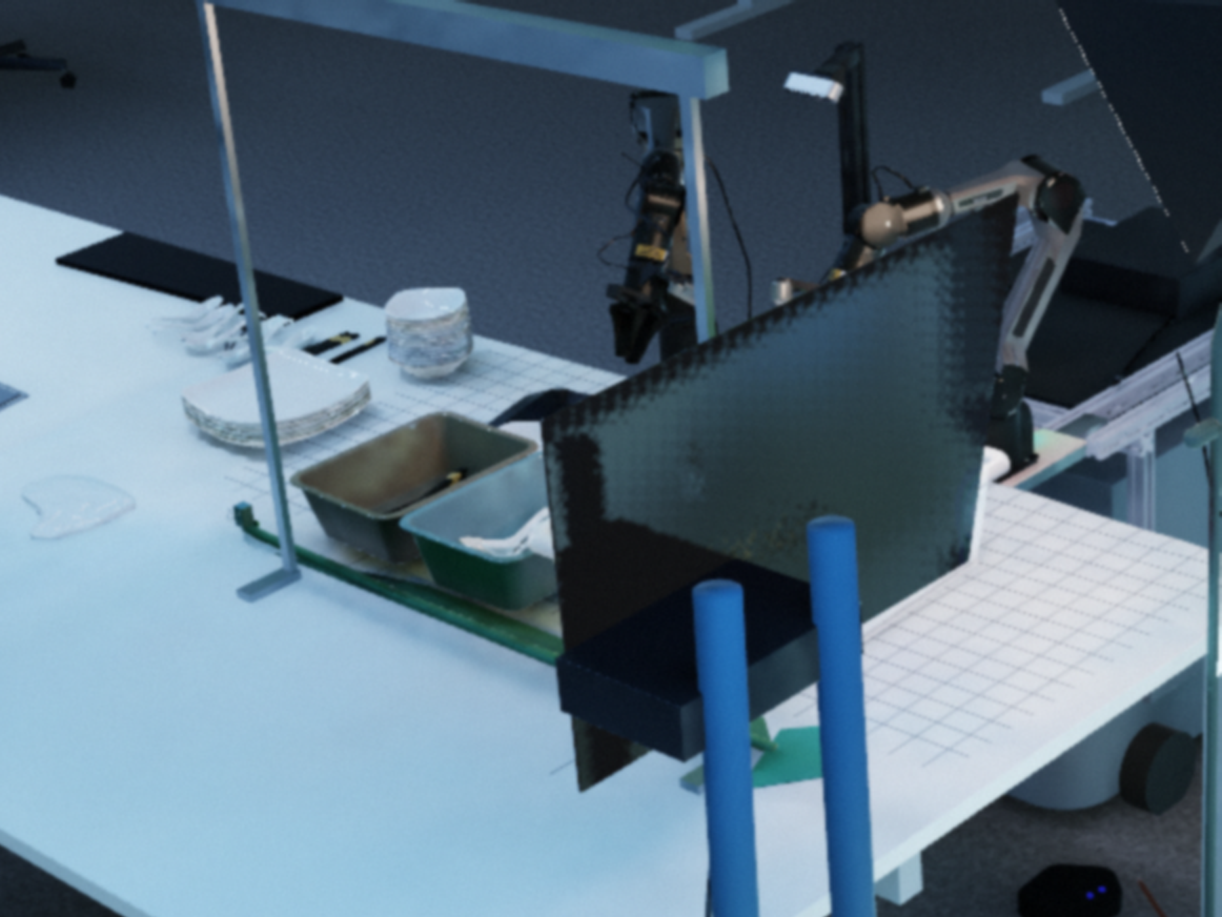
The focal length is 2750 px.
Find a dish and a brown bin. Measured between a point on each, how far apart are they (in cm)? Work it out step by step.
Dish: at (418, 304), depth ≈ 438.1 cm
Brown bin: at (365, 496), depth ≈ 391.1 cm
Offset in the image plane ≈ 32.2 cm
Depth offset = 438.1 - 391.1 = 47.0 cm
Straight-line distance = √(offset in the image plane² + depth offset²) = √(32.2² + 47.0²) = 57.0 cm
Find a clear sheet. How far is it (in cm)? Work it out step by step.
Location: (90, 494)
Opposite edges: (36, 512), (123, 488)
Size in the image = √((123 - 36)² + (512 - 488)²) = 90 px
Physical size ≈ 13.2 cm
Depth = focal length × physical size / size in the image = 2750 × 13.2 / 90 = 403.3 cm
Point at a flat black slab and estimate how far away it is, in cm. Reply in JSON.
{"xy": [128, 256], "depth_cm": 498.7}
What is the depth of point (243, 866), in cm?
310.8
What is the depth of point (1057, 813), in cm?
440.5
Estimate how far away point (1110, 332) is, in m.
4.33
